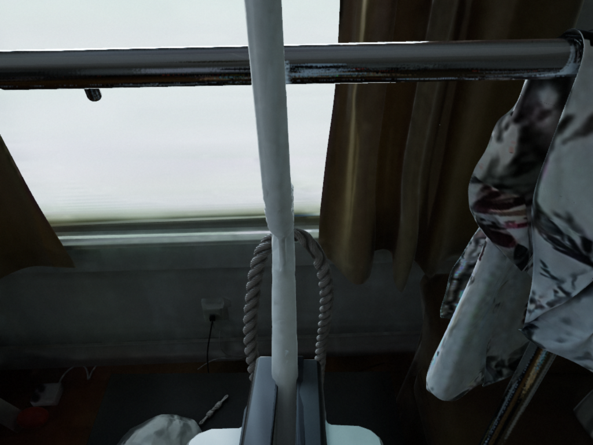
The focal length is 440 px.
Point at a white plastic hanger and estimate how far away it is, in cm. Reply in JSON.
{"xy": [260, 21], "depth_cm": 7.8}
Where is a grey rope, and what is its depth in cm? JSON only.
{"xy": [298, 233], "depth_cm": 33.1}
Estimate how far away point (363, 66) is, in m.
0.236
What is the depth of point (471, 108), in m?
1.044
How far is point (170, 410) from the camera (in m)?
1.328
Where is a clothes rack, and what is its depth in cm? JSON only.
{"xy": [414, 57], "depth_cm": 23.5}
